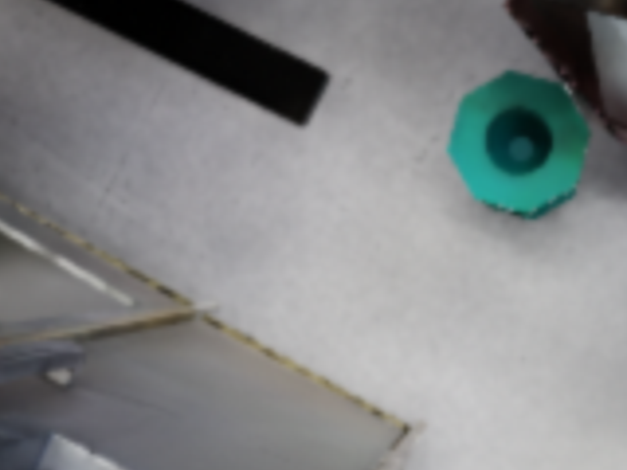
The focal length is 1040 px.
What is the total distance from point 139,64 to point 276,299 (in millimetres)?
317

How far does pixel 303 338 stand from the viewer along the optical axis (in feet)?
3.978

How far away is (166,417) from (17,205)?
1.707ft

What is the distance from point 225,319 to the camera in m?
1.234

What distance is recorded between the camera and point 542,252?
1.150 m

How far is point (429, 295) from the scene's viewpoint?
1.179 m

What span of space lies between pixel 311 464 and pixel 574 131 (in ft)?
1.231

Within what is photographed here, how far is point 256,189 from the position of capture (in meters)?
1.228

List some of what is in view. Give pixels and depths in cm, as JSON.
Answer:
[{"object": "green stand", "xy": [519, 115], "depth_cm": 99.4}]

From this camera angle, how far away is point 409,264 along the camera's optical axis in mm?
1185

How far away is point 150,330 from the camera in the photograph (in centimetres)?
104.0

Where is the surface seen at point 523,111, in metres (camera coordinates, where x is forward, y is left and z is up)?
(0.976, -0.201, 0.119)

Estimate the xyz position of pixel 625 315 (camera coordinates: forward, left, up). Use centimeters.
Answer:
(112.7, -34.9, -9.2)

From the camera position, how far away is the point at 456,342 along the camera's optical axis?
1.171m
